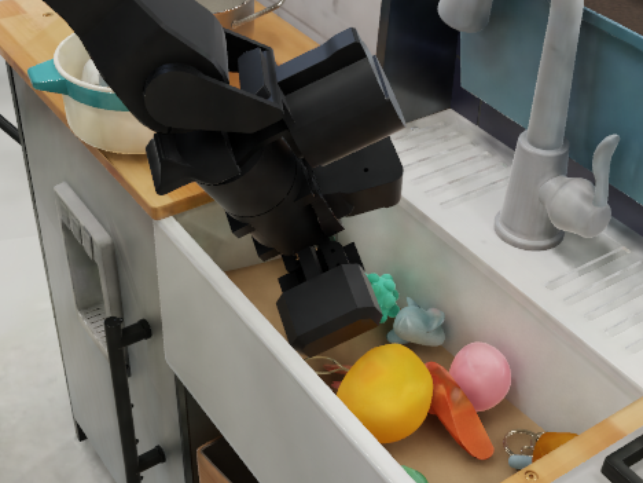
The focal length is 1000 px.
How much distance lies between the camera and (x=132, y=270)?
2.800 feet

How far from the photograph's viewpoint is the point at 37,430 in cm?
131.3

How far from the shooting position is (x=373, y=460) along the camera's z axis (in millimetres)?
558

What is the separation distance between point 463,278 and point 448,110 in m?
0.191

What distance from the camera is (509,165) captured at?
77.9 cm

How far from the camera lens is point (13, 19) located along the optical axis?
0.962 m

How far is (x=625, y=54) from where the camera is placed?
0.609 m

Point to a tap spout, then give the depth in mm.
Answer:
(551, 87), 630 mm

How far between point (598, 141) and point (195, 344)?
325 mm

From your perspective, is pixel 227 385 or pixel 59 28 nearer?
pixel 227 385

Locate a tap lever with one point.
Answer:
(598, 163)

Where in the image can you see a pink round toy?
(481,387)

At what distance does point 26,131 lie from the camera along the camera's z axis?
3.297 ft

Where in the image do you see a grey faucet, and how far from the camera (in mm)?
[542, 208], 676 mm

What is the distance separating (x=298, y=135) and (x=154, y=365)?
380 mm

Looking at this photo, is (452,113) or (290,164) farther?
(452,113)

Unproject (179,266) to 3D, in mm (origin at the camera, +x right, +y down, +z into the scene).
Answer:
(-102, 18, 724)

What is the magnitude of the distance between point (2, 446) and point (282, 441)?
0.742 meters

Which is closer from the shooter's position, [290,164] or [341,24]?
[290,164]

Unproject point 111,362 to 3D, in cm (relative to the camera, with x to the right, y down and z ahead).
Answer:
(-17.7, 10.2, 86.0)

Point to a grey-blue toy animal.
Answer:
[412,319]

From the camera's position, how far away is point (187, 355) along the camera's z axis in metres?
0.775
